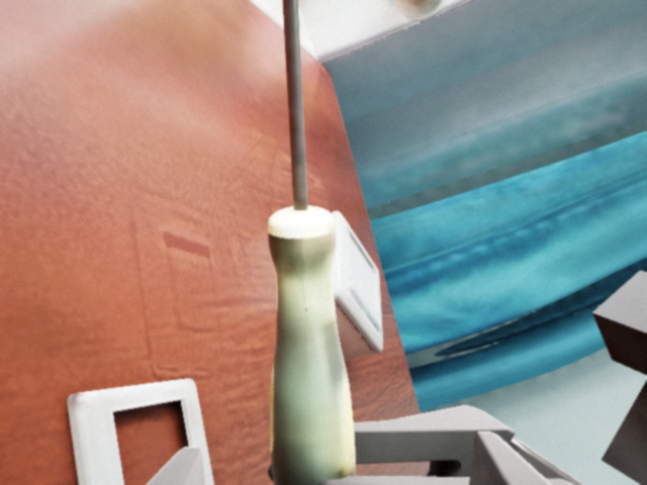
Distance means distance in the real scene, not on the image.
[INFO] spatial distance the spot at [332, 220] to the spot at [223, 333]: 27 centimetres
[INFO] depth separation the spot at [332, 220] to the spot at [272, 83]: 46 centimetres
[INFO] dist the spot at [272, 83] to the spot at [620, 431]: 46 centimetres
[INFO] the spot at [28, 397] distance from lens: 25 centimetres
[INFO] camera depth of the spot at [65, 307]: 28 centimetres
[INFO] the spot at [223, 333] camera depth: 40 centimetres
